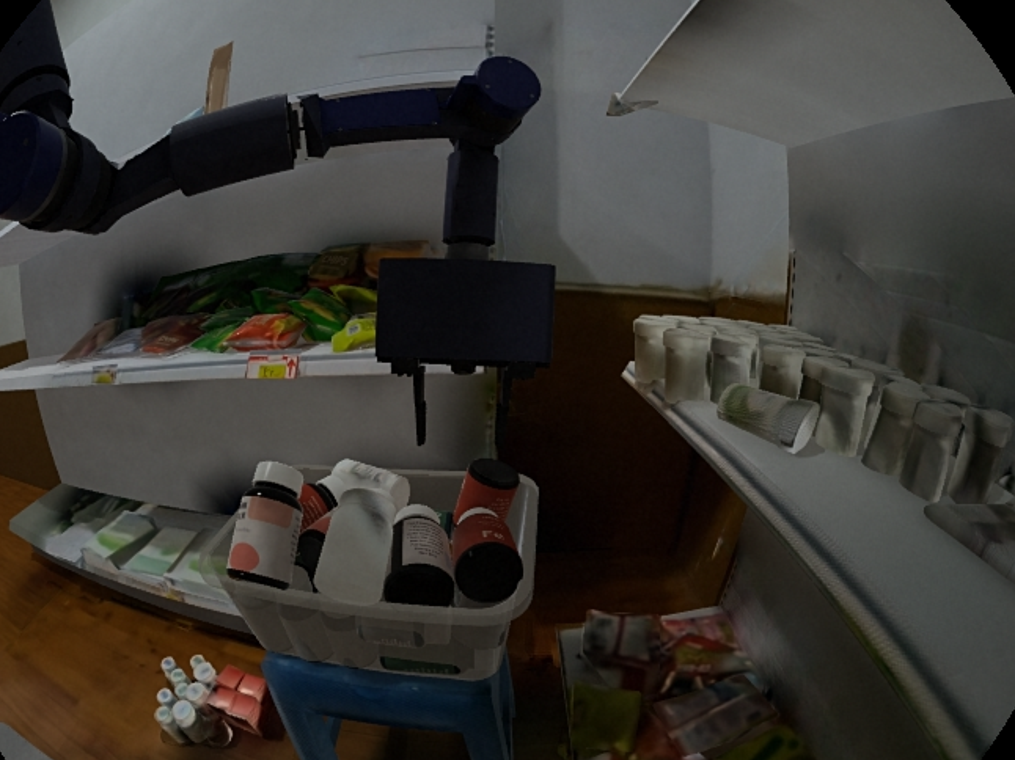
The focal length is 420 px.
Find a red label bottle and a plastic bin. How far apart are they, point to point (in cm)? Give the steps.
Red label bottle: pixel (483, 476), depth ≈ 42.8 cm
Plastic bin: pixel (473, 643), depth ≈ 31.8 cm
Difference in the image plane ≈ 13.0 cm
Depth difference = 42.8 - 31.8 = 11.0 cm
Distance = √(difference in the image plane² + depth difference²) = √(13.0² + 11.0²) = 17.0 cm
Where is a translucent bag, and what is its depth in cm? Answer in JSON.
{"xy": [949, 514], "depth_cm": 14.4}
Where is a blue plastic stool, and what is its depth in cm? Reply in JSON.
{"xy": [486, 705], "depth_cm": 34.2}
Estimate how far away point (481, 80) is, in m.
0.242
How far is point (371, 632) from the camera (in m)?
0.317
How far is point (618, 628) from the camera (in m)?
0.643
